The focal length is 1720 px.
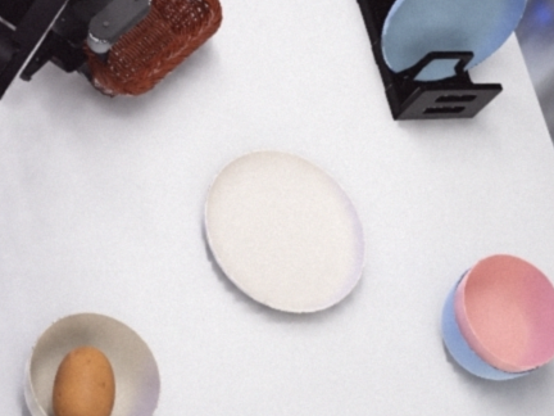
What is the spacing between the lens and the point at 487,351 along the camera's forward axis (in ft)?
6.37

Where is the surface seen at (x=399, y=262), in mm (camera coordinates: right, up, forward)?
(146, -65, 2049)

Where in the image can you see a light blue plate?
[457, 10]

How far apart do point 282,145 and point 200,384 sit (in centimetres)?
33.7

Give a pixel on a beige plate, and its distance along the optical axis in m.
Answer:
(257, 197), 1.996 m

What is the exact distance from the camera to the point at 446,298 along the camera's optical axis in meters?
2.00

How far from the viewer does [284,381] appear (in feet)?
6.26

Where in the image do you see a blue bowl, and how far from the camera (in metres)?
[476,362], 1.968 metres

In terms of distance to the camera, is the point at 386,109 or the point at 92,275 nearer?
the point at 92,275

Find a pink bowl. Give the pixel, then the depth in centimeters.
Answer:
[528,331], 204.3 centimeters

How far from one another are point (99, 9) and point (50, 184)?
22.2 centimetres

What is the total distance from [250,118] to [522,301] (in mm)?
392

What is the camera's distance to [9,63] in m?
1.49

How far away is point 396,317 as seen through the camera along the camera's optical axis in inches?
79.21

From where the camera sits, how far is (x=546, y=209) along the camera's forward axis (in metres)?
2.19

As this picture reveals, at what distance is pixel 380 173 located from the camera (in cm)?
209.6

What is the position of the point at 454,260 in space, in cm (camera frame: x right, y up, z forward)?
(21.6, -6.3, 208.7)

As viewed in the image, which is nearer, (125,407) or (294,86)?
(125,407)

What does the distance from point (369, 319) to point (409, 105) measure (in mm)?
285

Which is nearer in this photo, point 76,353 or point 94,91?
point 76,353

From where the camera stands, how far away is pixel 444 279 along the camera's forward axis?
6.783 feet
